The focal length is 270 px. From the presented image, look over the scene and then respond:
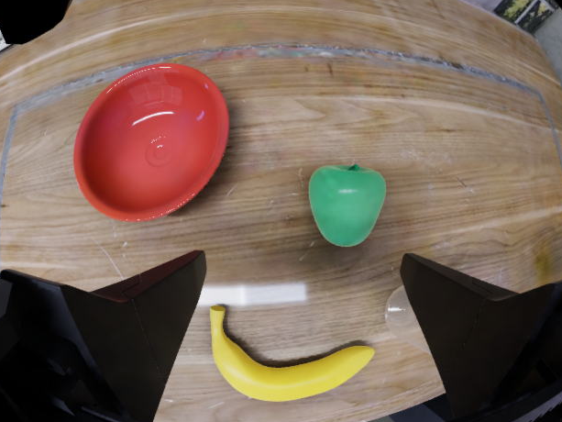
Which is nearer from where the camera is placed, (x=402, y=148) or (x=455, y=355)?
(x=455, y=355)

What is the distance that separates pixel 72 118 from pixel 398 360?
0.503 metres

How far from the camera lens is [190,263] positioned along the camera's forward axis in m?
0.092

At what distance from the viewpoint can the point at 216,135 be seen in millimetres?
238

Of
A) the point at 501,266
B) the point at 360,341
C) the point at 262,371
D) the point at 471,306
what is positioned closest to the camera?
the point at 471,306

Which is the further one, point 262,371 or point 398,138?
point 398,138

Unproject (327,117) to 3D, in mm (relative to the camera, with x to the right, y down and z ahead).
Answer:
(53, -106, 288)

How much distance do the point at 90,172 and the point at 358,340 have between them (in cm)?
32.4

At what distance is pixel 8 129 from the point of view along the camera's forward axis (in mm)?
249

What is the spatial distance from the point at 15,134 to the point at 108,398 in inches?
17.59

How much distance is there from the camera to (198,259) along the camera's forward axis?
0.329 ft

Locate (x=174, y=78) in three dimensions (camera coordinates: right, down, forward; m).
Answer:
(-0.109, -0.136, 0.235)

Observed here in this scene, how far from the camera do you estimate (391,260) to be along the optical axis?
0.881 ft

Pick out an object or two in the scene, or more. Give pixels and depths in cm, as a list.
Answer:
- banana (263, 381): 20.7 cm
- red bowl (180, 121): 26.4 cm
- green apple (343, 223): 21.3 cm

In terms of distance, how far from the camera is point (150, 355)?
0.064 m

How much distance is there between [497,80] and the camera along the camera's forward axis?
0.341 metres

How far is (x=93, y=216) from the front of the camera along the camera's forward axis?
247mm

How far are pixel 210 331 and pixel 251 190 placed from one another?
14.9 centimetres
